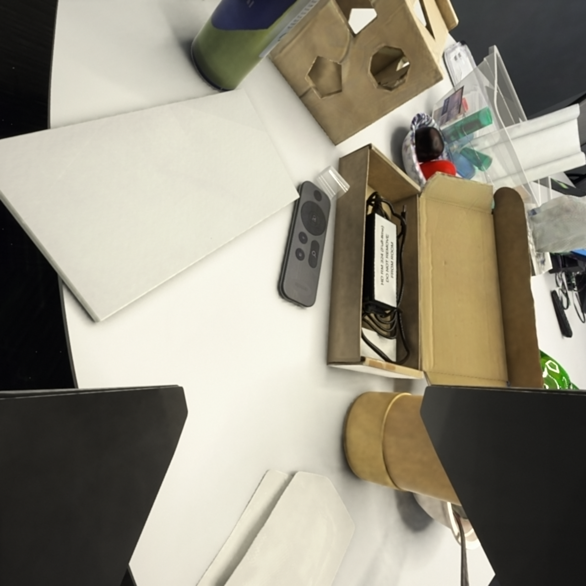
Please report the distance between the lens and the point at [161, 71].

28.3 cm

Depth to the dark gray remote control at [312, 214], please.

37.2 cm

If I drew a straight line from the dark gray remote control at [312, 214] to the point at [53, 567], how long would it be?

35.0 cm

